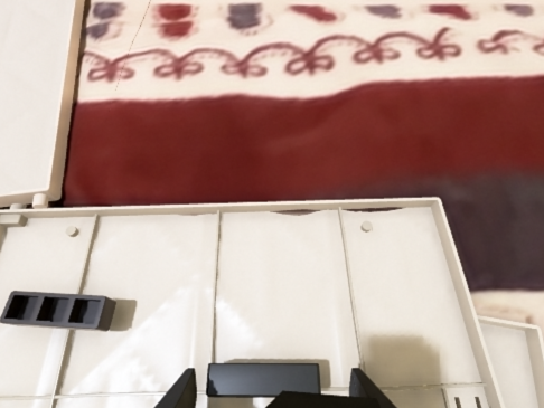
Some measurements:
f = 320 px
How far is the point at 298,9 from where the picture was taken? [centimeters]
About 25.2 cm.
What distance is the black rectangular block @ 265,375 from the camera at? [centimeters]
Roughly 12.4 cm.
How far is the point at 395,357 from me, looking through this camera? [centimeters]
That's 14.9 cm.
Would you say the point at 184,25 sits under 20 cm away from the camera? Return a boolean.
false
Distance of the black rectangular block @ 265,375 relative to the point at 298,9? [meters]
0.256 m or so.
